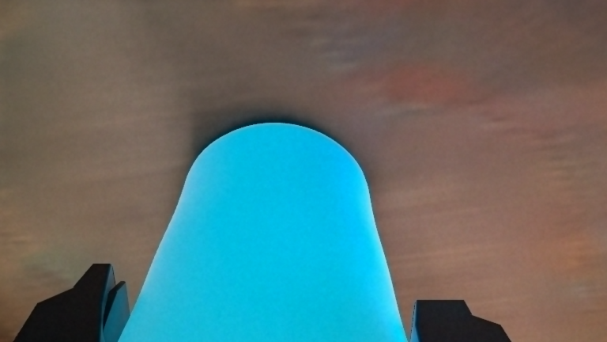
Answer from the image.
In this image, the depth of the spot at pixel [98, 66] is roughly 10.7 cm.
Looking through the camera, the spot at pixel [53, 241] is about 13.0 cm away.
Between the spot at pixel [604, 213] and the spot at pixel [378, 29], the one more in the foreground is the spot at pixel [378, 29].
